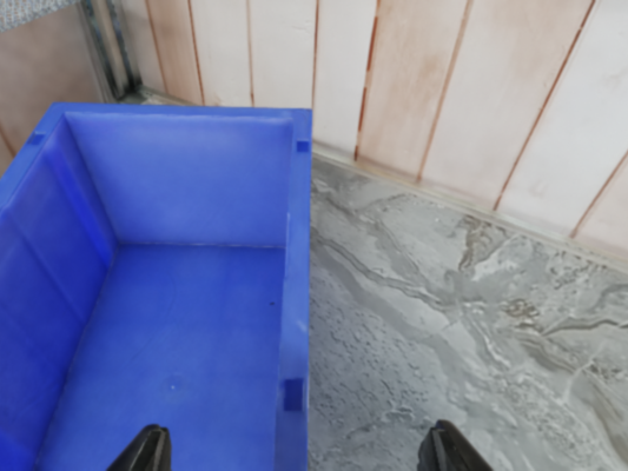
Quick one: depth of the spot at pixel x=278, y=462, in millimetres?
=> around 137 millimetres
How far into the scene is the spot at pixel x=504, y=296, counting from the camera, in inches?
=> around 12.6 inches
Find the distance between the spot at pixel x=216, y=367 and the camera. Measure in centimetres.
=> around 27.1 centimetres
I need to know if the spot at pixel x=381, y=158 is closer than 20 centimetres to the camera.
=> no
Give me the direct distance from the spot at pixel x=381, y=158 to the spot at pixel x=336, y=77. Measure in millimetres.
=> around 86 millimetres
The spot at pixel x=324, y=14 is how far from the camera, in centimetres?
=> around 37.3 centimetres
